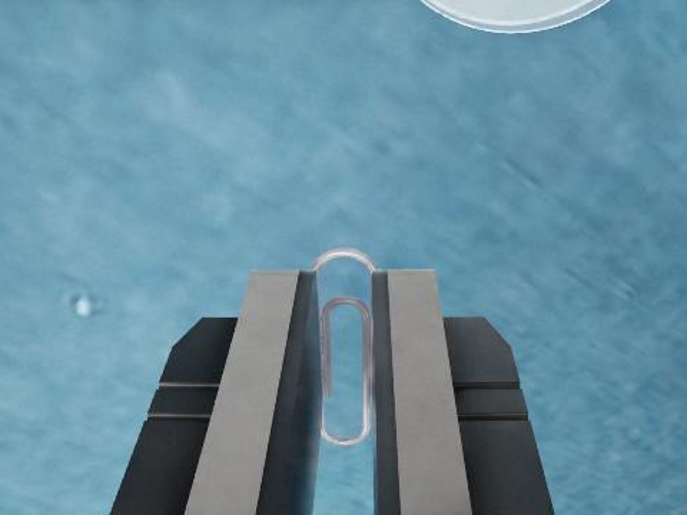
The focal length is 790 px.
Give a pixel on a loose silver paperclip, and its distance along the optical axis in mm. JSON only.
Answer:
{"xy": [368, 328], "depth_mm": 89}

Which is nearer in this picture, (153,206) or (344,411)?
(153,206)

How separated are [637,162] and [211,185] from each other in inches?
3.99

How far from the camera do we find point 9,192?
0.630 ft

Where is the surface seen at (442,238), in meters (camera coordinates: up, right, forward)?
(0.005, 0.025, 0.196)

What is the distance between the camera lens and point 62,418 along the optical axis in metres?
0.232

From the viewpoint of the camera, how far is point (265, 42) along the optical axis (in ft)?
0.559

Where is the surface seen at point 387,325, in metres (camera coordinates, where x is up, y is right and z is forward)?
(-0.006, 0.004, 0.074)

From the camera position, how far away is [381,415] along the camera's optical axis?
6.4 cm

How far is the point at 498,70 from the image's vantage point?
0.172 m

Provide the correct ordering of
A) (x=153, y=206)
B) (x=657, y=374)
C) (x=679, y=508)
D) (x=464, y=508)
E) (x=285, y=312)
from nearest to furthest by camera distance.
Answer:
(x=464, y=508) < (x=285, y=312) < (x=153, y=206) < (x=657, y=374) < (x=679, y=508)

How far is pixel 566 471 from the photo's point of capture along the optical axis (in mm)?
239

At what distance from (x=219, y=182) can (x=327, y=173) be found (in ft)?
0.085

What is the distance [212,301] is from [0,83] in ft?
0.236

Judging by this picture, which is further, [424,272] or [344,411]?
[344,411]

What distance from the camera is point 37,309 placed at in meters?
0.211

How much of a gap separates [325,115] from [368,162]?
15 mm

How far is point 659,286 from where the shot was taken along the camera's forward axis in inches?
7.95
